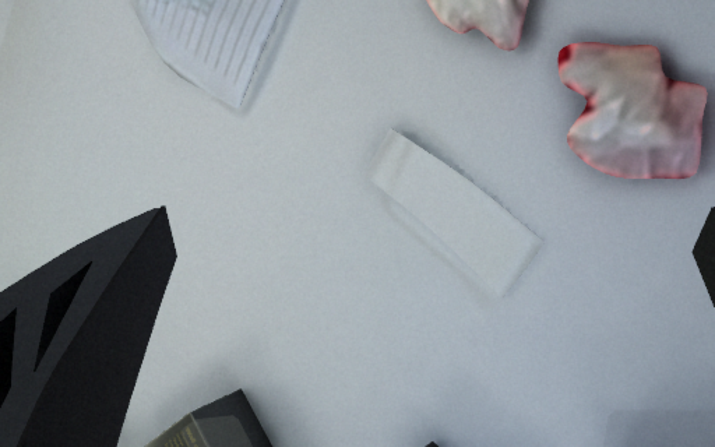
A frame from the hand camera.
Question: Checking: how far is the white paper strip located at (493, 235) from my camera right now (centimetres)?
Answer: About 26.5 cm

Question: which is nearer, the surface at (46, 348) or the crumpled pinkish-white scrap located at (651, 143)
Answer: The surface at (46, 348)

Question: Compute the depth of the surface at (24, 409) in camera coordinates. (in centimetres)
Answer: About 8.2 cm

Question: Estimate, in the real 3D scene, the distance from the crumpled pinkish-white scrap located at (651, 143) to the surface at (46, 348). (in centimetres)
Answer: About 19.0 cm

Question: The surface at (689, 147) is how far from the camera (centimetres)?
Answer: About 22.0 cm

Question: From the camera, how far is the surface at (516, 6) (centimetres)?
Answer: About 24.1 cm

